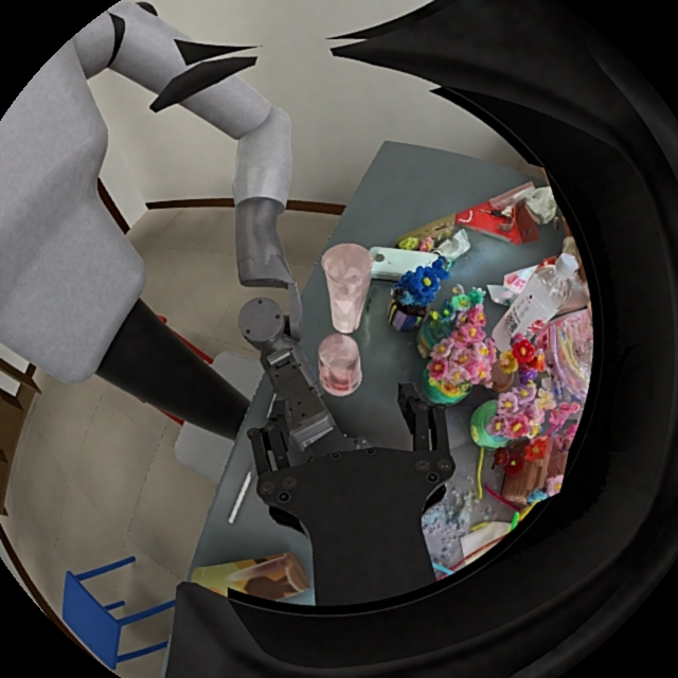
Query: Per the end effector's camera, does it need to go up or down to point at the striped pot near 423,282?
Result: Up.
Query: How far do the fingertips need to slide left or right to match up with the striped pot near 423,282?
Result: 12.6 cm right.
Query: In the wrist image, what vertical offset does the green pot near 504,425 have from the end effector's pointing axis?
Result: 12.4 cm down.
Query: How would the gripper need to translate, in its own coordinates, for its tips to touch the spot at pixel 231,101?
Result: 12.6 cm left, 28.0 cm up, 25.3 cm forward.
Query: Give the along-axis distance from the fingertip plane to the striped pot near 423,282.
Result: 19.5 cm.
Query: How far away from the viewer does the teal pot near 469,358 sit?
Result: 32.9 cm.
Query: Quick check: the spot at pixel 304,412 or the spot at pixel 438,386, which is closer to the claw?
Result: The spot at pixel 304,412.
